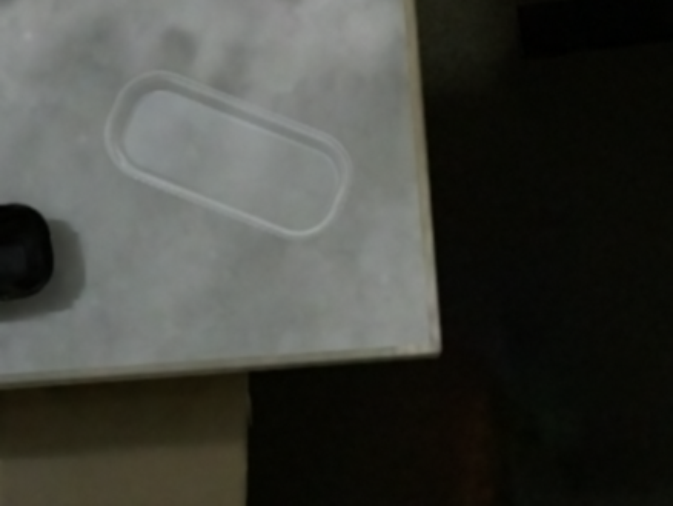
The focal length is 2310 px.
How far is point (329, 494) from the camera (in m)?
3.049
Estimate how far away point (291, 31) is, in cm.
239.6
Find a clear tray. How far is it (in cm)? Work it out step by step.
Location: (243, 137)
Edge pixels: (112, 109), (345, 202)
Size in the image = sqrt((345 - 112)**2 + (202 - 109)**2) = 251 px
Real size ~ 25.4 cm
Depth = focal length * real size / size in the image = 2310 * 25.4 / 251 = 233.8 cm
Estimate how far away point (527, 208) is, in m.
3.146
